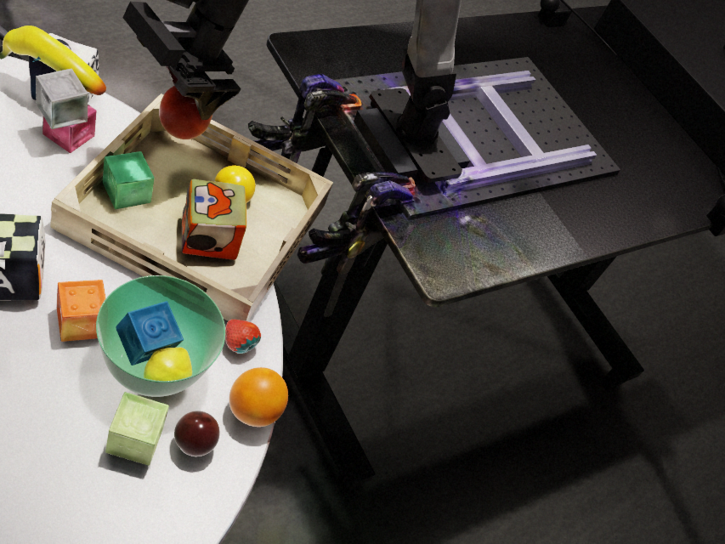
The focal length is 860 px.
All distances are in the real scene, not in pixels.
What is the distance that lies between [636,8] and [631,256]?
104.8cm

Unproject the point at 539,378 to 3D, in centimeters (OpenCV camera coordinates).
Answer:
(45.7, 27.6, 222.7)

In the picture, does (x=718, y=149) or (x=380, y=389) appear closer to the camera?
(x=718, y=149)

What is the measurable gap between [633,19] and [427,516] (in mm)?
1130

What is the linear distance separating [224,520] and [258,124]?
667 mm

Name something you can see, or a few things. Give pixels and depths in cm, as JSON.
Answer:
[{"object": "orange ball", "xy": [248, 391], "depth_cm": 102.6}, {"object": "blue cube", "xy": [155, 330], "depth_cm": 104.0}, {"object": "light green block", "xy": [132, 426], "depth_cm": 96.9}, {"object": "multicoloured cube", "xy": [206, 226], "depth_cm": 114.6}, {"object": "yellow banana", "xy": [18, 41], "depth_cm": 122.9}, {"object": "green cube", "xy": [131, 184], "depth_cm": 119.4}]

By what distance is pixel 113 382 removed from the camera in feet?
3.452

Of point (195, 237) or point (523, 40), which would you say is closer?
point (195, 237)

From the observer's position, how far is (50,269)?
1.126 metres

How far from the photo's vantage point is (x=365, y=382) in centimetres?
206.0

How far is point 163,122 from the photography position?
1.222 metres

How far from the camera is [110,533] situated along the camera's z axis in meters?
0.939

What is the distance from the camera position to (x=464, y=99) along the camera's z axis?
151.8 centimetres

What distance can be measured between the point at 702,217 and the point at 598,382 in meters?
0.841

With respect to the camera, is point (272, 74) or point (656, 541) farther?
point (272, 74)

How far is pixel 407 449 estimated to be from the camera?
1.981 metres

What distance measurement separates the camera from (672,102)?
5.559 ft

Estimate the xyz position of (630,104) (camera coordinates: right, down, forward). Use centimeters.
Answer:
(52.5, -32.9, 168.9)
